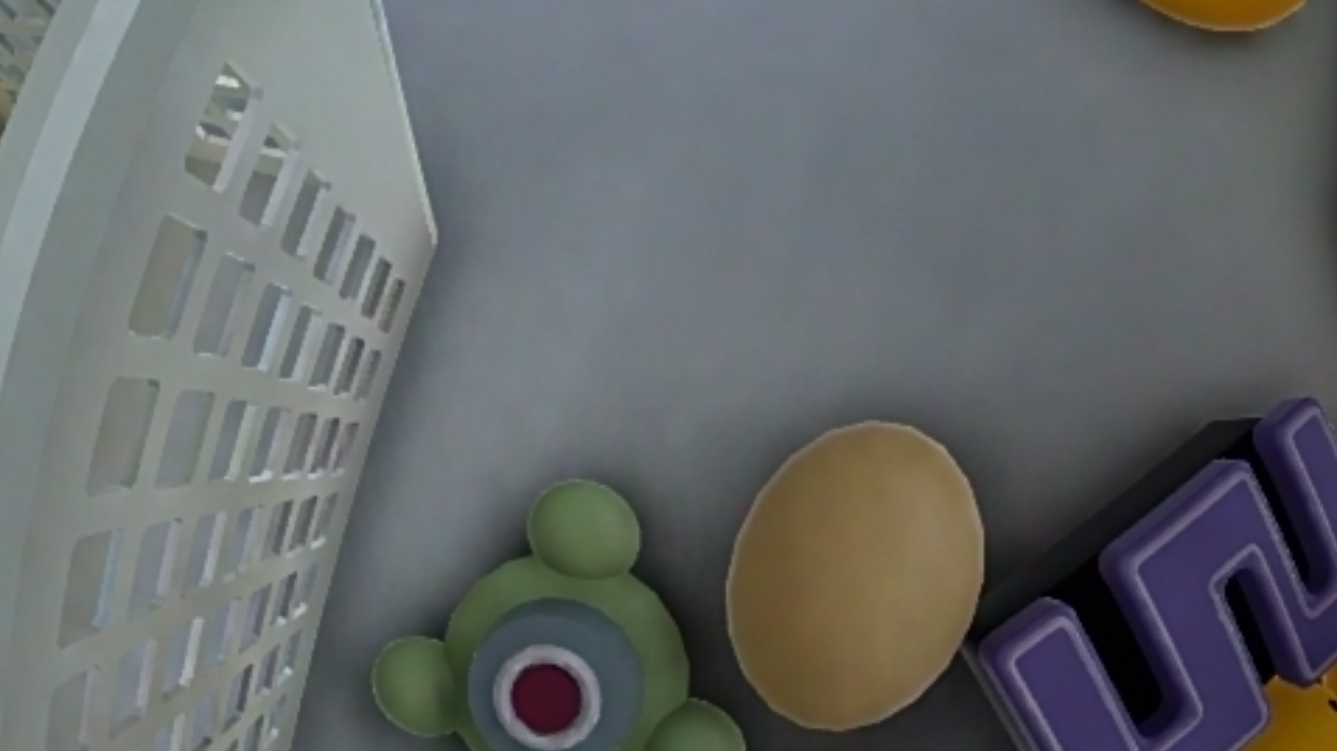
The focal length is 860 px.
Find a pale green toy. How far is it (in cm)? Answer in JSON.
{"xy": [595, 640], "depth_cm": 12.0}
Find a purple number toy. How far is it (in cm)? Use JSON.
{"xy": [1220, 547], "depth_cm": 10.6}
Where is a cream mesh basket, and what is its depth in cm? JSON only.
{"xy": [158, 533], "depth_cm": 13.9}
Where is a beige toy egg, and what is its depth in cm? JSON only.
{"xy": [884, 570], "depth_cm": 10.3}
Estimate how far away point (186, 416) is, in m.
0.137
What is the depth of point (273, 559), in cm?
10.5
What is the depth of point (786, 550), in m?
0.109
